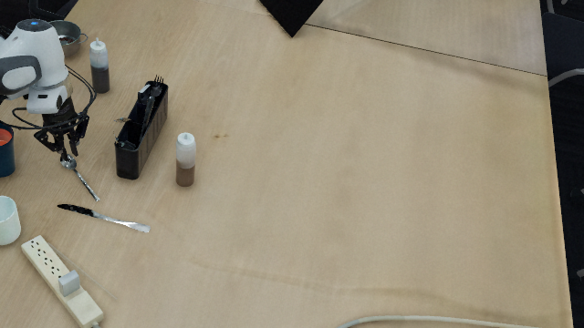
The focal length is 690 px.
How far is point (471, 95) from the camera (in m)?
2.133
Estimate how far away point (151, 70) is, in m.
2.029
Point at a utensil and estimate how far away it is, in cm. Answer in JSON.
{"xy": [150, 101], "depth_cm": 170.1}
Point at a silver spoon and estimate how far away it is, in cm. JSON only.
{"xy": [69, 166], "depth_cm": 174.0}
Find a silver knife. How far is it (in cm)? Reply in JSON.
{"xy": [130, 223], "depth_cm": 164.1}
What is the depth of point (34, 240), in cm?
154.7
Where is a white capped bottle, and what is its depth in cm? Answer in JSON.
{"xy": [182, 166], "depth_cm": 168.2}
